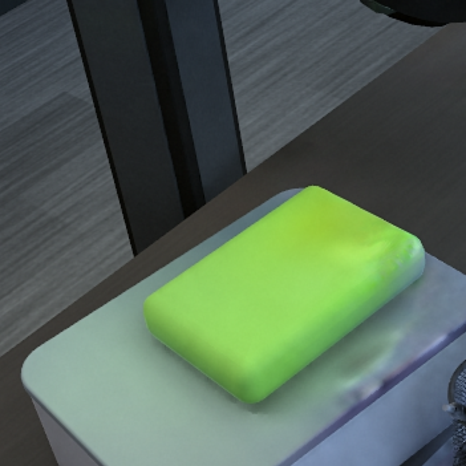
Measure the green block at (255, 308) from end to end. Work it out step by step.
Real size ≈ 18.6 cm
Endpoints: (187, 362), (375, 216)
Size in the image = √((375 - 187)² + (362 - 216)²) = 238 px
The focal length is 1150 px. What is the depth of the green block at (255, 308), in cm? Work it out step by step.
Distance from the camera = focal length · real size / size in the image = 1150 · 18.6 / 238 = 89.9 cm
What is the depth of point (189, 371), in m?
0.84
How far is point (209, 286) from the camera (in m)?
0.85
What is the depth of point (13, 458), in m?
0.95
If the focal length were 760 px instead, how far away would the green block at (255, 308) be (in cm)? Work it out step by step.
Distance from the camera = focal length · real size / size in the image = 760 · 18.6 / 238 = 59.4 cm
